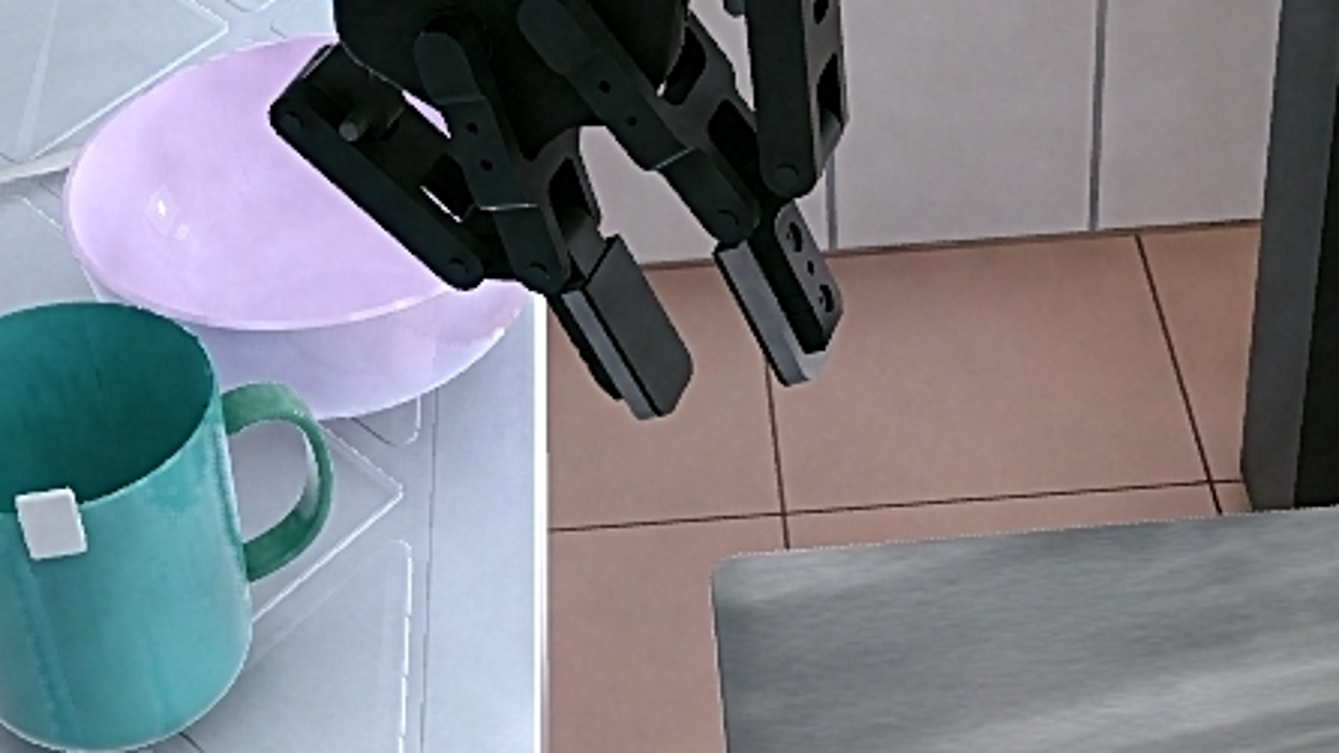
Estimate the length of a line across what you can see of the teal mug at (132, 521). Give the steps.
True size: about 11.5 cm
Opposite edges: (48, 306), (207, 710)
Apparent size = sqrt((207 - 48)^2 + (710 - 306)^2) = 434 px
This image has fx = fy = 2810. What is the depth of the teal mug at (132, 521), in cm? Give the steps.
Distance = focal length * true size / apparent size = 2810 * 11.5 / 434 = 74.5 cm
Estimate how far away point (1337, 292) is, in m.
1.70
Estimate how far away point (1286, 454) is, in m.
1.81
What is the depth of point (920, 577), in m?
0.79
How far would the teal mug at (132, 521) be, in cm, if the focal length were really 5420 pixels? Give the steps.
Distance = focal length * true size / apparent size = 5420 * 11.5 / 434 = 143.6 cm
